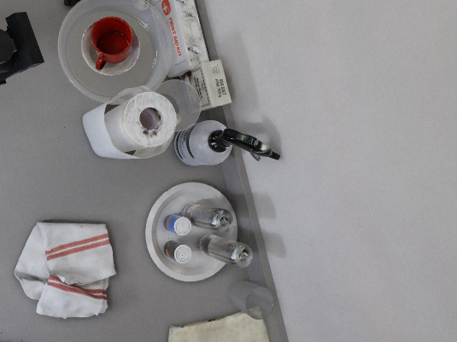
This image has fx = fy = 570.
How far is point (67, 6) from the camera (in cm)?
134.4
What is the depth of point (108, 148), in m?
1.128
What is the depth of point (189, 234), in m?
1.365
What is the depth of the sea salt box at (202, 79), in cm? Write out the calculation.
Physical size ~ 10.1 cm
Opposite edges: (198, 64), (211, 108)
Size in the image = sqrt((211 - 198)**2 + (108 - 64)**2) = 46 px
Distance = focal length * physical size / size in the image = 570 * 10.1 / 46 = 125.2 cm
